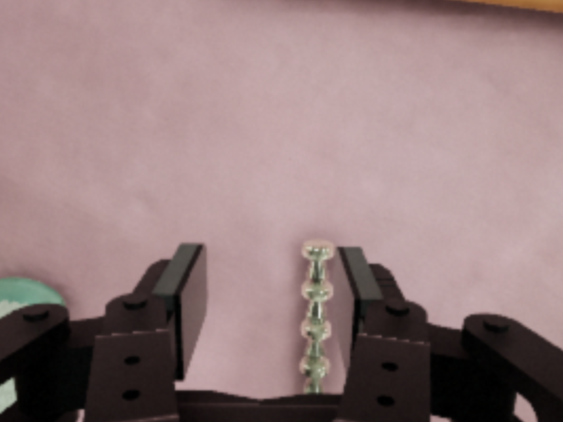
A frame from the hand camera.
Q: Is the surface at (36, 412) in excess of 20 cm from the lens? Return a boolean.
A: false
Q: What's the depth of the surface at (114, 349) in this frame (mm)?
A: 87 mm
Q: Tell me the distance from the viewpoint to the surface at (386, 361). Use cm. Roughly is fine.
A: 9 cm
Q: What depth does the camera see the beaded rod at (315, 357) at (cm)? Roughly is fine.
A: 21 cm
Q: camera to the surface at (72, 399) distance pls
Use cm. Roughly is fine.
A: 11 cm
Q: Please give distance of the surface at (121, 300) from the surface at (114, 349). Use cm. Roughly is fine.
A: 3 cm
